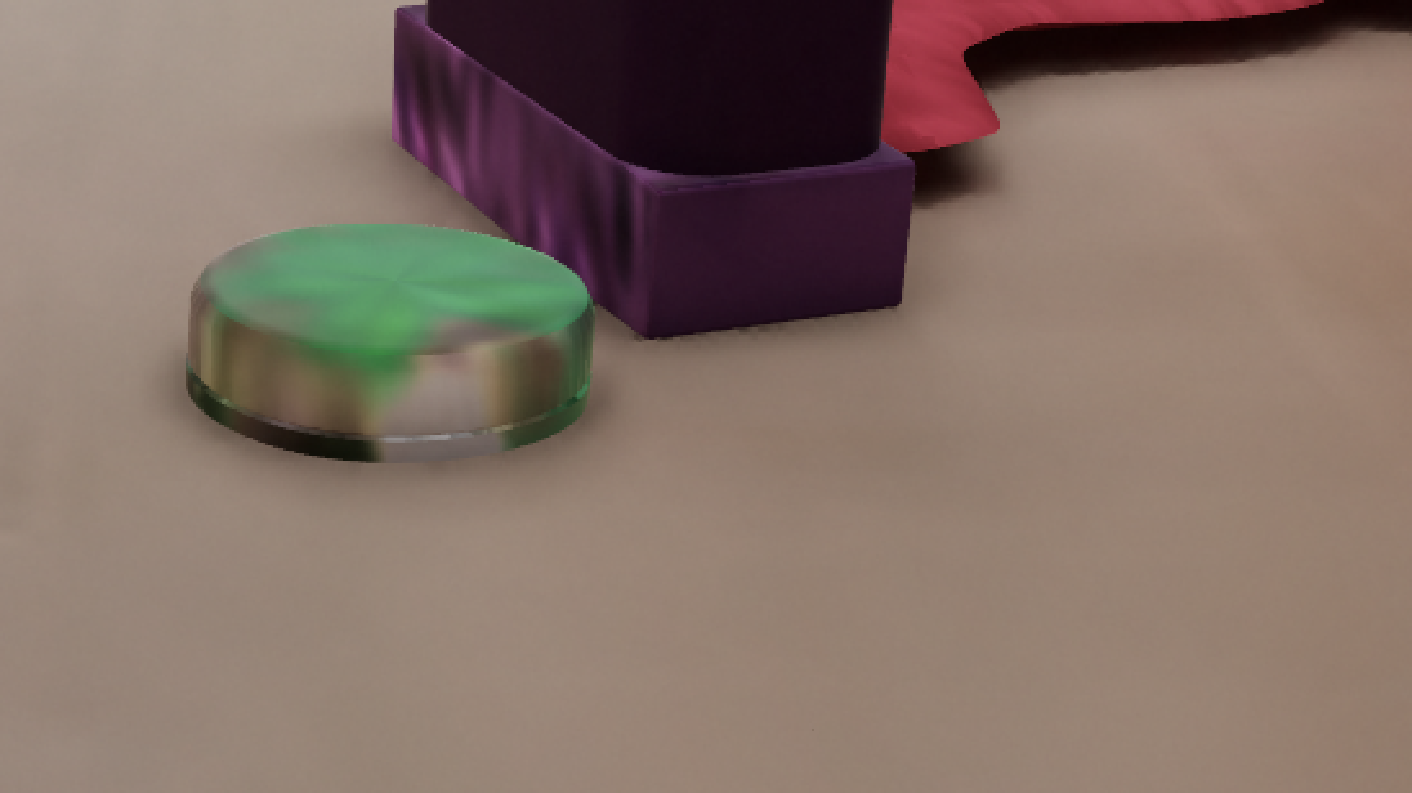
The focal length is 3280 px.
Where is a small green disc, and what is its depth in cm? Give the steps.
Position in the image: (341, 364)
Edges: (188, 343), (591, 343)
Size in pixels = 591 − 188 = 403 px
True size ≈ 3.6 cm
Depth = focal length × true size / size in pixels = 3280 × 3.6 / 403 = 29.3 cm
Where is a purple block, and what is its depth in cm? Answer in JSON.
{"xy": [557, 63], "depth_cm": 32.6}
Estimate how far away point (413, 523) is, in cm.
27.4
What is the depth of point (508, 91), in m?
0.336
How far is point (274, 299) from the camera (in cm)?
29.1
